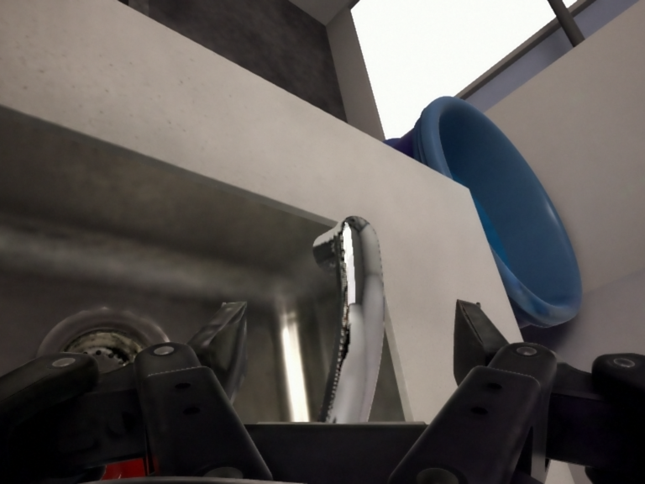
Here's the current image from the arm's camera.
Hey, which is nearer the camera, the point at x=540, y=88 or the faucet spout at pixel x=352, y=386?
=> In the depth comparison of the point at x=540, y=88 and the faucet spout at pixel x=352, y=386, the closer one is the faucet spout at pixel x=352, y=386.
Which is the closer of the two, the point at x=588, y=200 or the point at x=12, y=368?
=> Looking at the point at x=588, y=200 and the point at x=12, y=368, the camera sits closer to the point at x=12, y=368.
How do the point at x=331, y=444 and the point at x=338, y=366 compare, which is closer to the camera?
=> From the camera's viewpoint, the closer of the point at x=331, y=444 and the point at x=338, y=366 is the point at x=331, y=444.
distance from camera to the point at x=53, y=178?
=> Relative to the camera, the point at x=53, y=178 sits at a depth of 15.4 inches.
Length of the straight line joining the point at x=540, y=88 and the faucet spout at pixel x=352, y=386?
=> The real-world distance between the point at x=540, y=88 and the faucet spout at pixel x=352, y=386 is approximately 54.7 inches.
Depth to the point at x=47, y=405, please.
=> The point at x=47, y=405 lies at roughly 3.9 inches from the camera.
